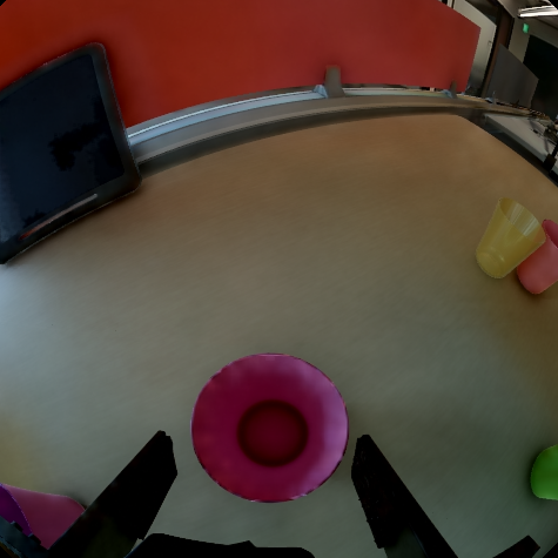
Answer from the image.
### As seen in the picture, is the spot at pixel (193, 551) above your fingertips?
No

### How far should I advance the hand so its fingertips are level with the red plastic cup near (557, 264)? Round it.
Around 9cm

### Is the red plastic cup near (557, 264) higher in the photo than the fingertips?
Yes

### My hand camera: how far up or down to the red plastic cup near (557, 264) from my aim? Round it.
Up: 10cm

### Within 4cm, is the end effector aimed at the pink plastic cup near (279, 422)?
Yes

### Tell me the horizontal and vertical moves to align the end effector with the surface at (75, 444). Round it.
Left: 17cm; down: 6cm

